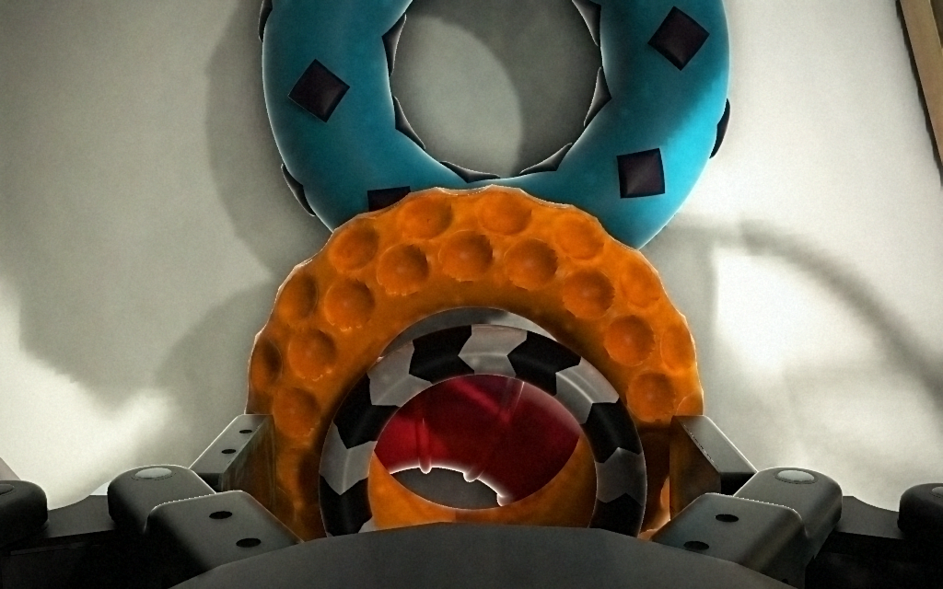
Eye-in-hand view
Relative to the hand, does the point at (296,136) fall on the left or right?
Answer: Left
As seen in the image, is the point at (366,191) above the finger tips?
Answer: Yes
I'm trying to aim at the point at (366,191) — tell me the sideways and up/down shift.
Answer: 1 in left, 2 in up
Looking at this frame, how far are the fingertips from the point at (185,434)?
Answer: 3 in
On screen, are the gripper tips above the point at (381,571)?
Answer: Yes
